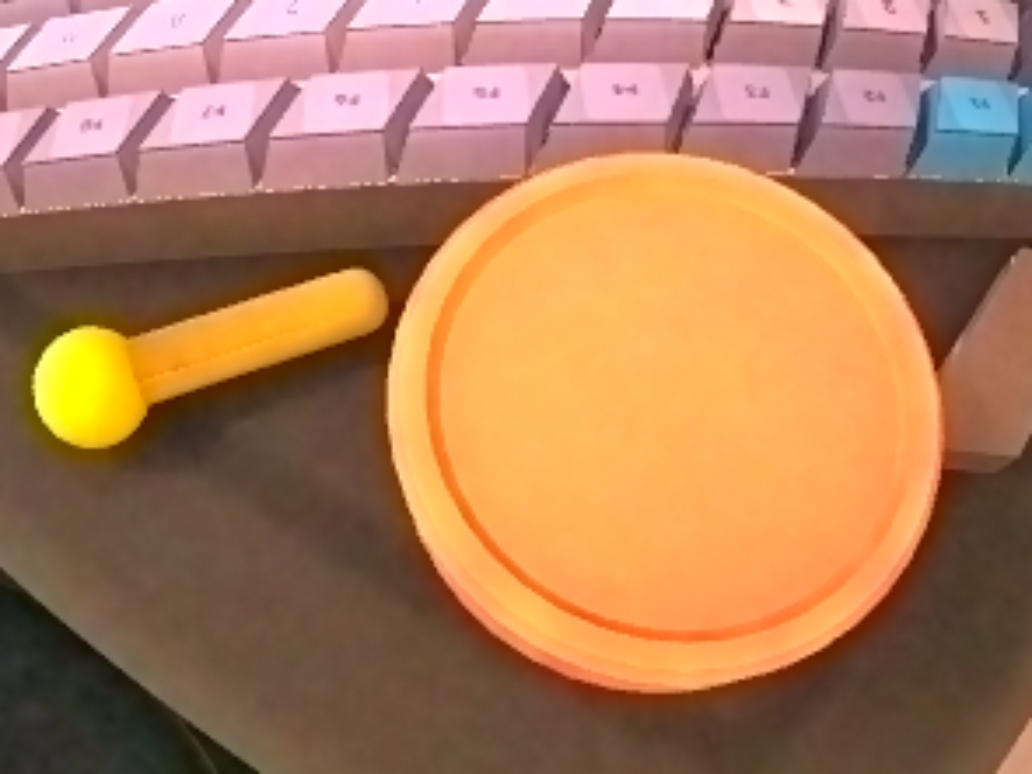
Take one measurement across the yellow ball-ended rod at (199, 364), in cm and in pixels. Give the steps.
True size ≈ 4.9 cm
Endpoints: (35, 400), (381, 325)
Size in the image = √((381 − 35)² + (400 − 325)²) = 354 px
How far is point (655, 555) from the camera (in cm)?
6.0
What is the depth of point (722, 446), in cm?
6.4
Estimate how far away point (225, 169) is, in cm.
11.5
